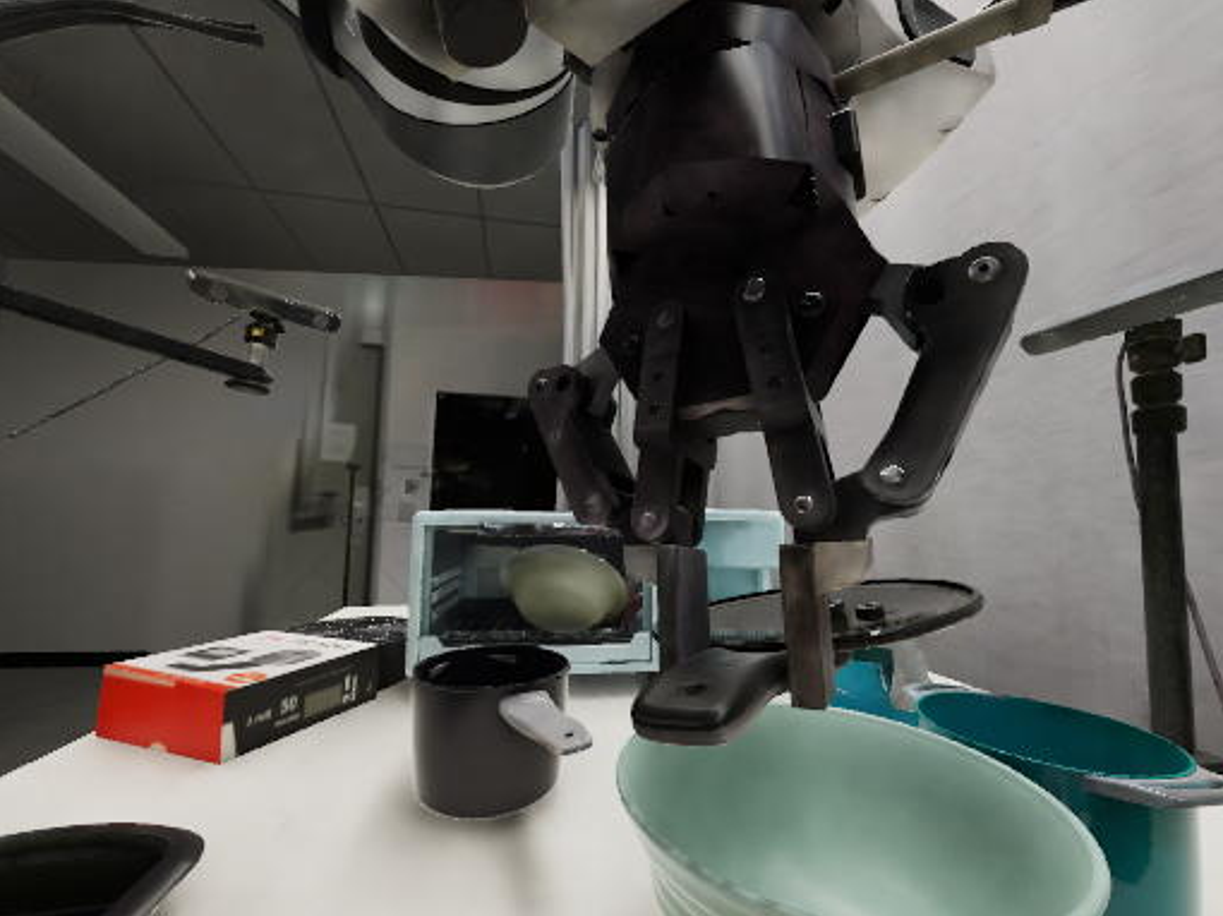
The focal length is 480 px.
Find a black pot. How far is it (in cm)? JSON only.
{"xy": [497, 703], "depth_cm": 31.0}
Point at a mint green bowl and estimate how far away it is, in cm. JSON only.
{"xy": [965, 902], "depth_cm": 20.0}
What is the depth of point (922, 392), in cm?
10.4
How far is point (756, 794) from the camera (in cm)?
26.0
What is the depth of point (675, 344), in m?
0.134
